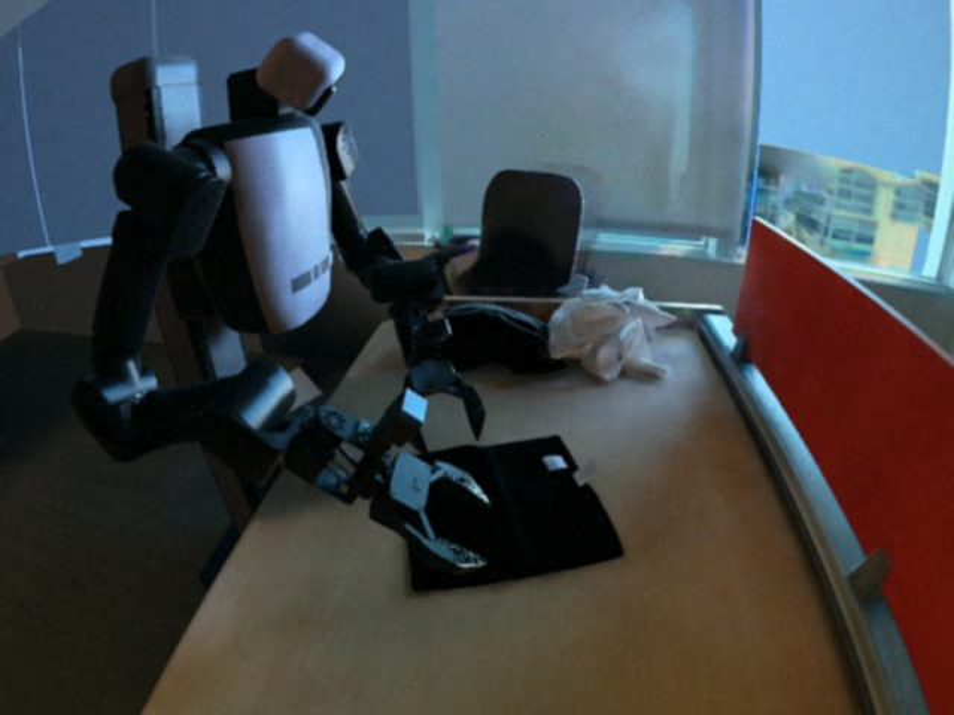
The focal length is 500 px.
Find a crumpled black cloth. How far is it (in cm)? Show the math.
Location: (532, 359)
Opposite edges: (514, 339), (563, 369)
Apparent size = √((563 - 514)² + (369 - 339)²) = 57 px
Physical size ≈ 13.7 cm
Distance = focal length × physical size / apparent size = 500 × 13.7 / 57 = 120.2 cm
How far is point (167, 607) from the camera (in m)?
1.304
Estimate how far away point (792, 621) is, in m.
0.534
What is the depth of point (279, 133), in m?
0.623
